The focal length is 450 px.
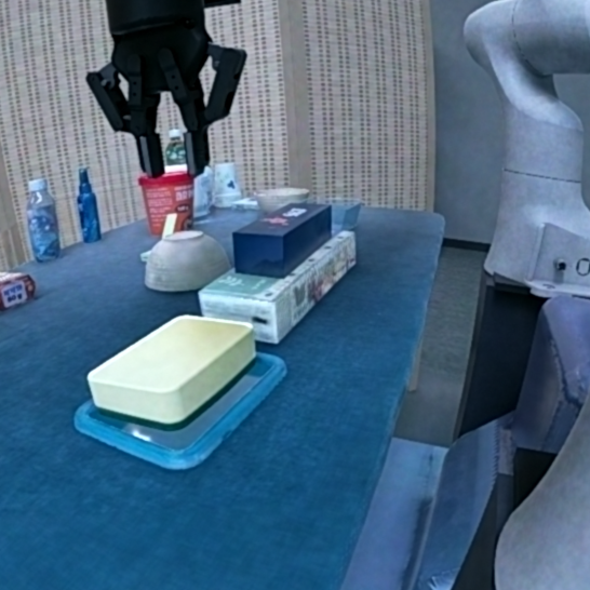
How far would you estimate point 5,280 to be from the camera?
19.93 inches

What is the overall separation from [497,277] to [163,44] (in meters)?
0.46

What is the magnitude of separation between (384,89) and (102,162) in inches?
35.74

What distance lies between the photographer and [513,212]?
53.6 cm

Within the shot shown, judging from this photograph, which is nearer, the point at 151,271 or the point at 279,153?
the point at 151,271

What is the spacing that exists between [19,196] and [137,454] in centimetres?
131.1

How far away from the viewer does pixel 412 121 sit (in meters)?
1.35

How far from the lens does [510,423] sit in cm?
49.8

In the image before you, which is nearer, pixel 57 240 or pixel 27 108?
pixel 57 240

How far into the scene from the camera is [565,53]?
1.358ft

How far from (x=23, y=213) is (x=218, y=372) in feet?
4.23

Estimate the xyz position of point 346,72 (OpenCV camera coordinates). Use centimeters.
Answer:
(16.3, -65.2, 121.9)

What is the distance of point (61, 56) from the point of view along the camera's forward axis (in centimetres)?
116.9

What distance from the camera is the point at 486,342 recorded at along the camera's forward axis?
57.3 centimetres

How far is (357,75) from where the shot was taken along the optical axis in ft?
4.05

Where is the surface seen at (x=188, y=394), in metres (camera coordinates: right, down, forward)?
(-0.064, 0.060, 0.263)

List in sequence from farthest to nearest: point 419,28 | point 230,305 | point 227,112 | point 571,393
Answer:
1. point 419,28
2. point 230,305
3. point 227,112
4. point 571,393

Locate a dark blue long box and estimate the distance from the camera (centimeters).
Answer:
(259, 244), 41.5 centimeters
